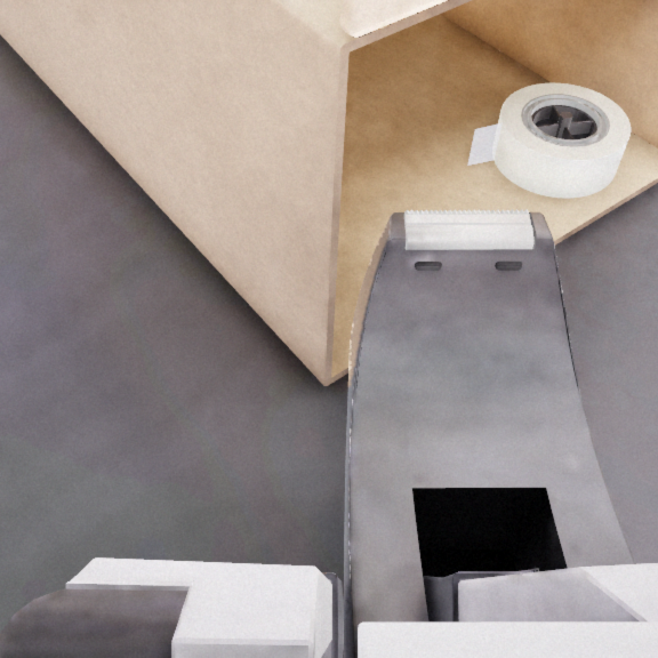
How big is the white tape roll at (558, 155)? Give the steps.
Real size ≈ 4.9 cm
Edge pixels: (499, 116), (619, 163)
Apparent size = √((619 - 499)² + (163 - 116)²) = 129 px
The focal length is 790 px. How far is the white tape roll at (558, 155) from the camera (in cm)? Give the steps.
Depth = focal length · real size / apparent size = 790 · 4.9 / 129 = 30.0 cm
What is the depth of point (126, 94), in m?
0.28
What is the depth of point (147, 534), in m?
0.22
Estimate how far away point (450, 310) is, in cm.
16.9
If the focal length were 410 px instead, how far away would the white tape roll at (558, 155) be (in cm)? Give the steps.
Depth = focal length · real size / apparent size = 410 · 4.9 / 129 = 15.6 cm
